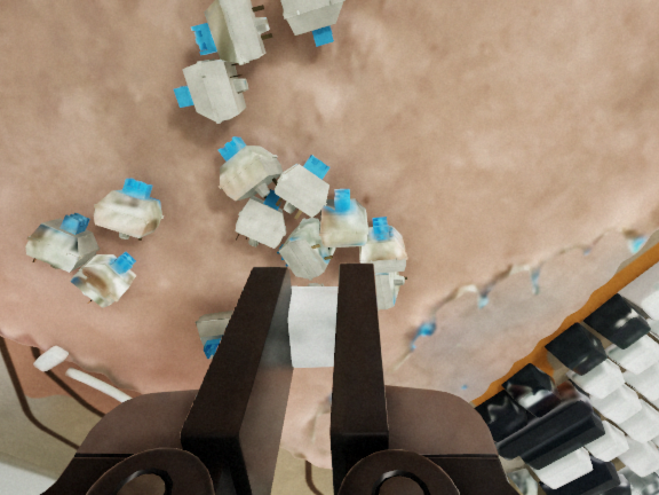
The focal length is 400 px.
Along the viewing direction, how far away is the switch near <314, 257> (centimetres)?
~12.2 centimetres
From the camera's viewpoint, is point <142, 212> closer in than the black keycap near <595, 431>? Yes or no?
Yes
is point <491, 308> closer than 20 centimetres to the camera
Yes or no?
Yes
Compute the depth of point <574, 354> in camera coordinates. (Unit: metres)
~0.148 metres
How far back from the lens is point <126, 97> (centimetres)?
~11.6 centimetres
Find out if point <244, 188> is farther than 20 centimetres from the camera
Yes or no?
No
